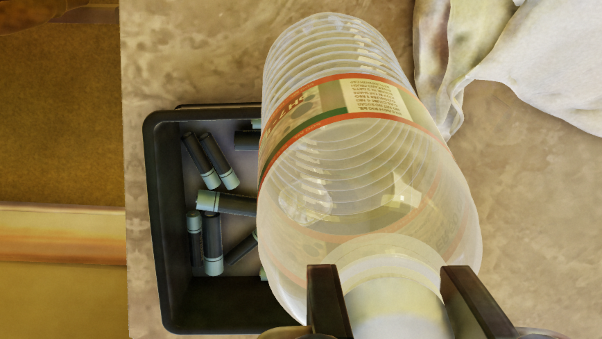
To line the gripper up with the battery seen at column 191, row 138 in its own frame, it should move 77 mm to the left and 31 mm down.
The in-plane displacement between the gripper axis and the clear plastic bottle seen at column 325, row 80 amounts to 9 mm to the left and 44 mm up.
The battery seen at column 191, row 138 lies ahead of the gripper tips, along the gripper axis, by 306 mm.
